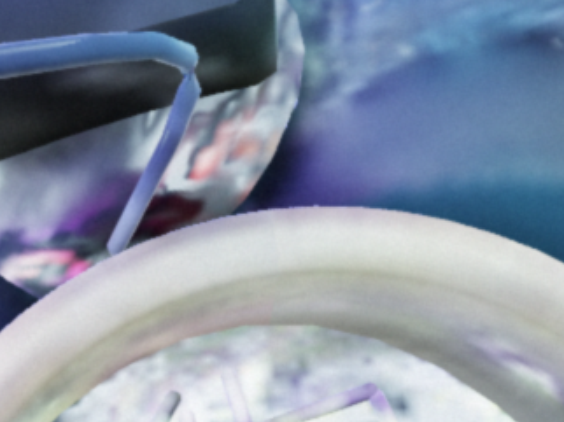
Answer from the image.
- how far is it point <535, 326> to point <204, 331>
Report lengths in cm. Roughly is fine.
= 4
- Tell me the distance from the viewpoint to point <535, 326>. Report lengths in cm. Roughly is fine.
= 11
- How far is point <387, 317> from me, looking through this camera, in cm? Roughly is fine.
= 12
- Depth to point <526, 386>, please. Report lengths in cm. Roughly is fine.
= 12
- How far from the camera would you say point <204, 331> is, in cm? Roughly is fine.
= 12
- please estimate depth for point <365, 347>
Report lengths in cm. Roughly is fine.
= 11
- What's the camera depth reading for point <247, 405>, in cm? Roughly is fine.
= 11
